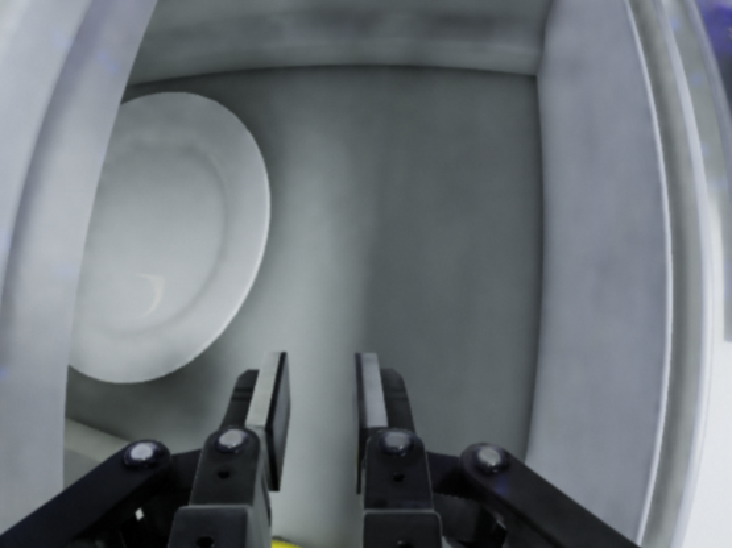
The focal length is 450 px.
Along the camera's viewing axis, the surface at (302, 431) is 23.1 centimetres out.
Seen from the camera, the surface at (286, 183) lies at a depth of 25.9 centimetres.
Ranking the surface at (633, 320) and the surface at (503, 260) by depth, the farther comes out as the surface at (503, 260).
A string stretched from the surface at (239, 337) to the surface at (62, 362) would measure 12.6 centimetres.
